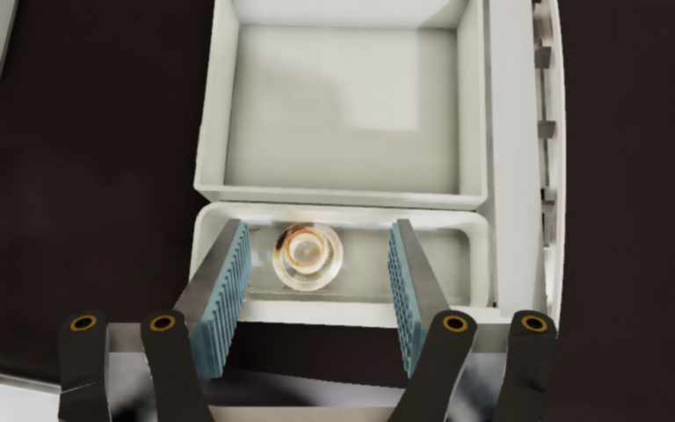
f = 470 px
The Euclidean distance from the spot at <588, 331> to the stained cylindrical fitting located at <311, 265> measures 165 millimeters.
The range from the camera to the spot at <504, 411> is 97 millimeters.
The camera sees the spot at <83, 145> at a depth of 235 millimeters.
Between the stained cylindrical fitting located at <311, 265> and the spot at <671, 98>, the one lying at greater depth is the spot at <671, 98>.
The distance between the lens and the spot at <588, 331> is 255 millimeters.
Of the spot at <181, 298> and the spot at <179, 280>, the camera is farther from the spot at <179, 280>.
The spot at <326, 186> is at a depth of 232 millimeters.
